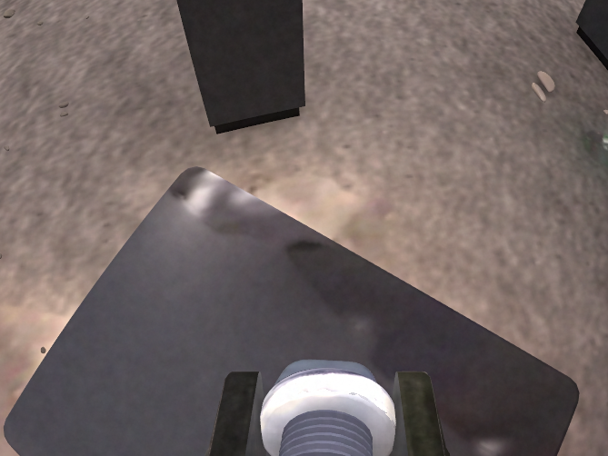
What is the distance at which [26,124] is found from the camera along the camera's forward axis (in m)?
0.586

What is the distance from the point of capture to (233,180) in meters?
0.517

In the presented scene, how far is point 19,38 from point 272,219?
0.755m

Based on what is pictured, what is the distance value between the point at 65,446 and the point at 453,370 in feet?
0.639

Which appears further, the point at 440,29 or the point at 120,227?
the point at 440,29

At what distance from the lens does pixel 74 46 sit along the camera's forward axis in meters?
0.666

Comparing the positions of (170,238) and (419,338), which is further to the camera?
(170,238)

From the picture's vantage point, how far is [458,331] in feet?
0.714

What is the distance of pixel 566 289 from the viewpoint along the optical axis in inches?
17.27

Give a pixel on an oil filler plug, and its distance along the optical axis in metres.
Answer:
[301,428], 0.086 metres

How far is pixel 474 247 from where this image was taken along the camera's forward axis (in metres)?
0.467

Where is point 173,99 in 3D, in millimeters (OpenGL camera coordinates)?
(-171, 169, -586)

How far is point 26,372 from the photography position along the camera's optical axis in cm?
41.3

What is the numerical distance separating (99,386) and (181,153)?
37.1 cm

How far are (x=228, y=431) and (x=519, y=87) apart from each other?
25.02 inches

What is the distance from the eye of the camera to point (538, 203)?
1.610 ft

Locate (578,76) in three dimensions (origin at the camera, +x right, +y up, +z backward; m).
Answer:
(0.406, 0.234, -0.598)

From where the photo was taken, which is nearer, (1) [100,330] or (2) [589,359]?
(1) [100,330]
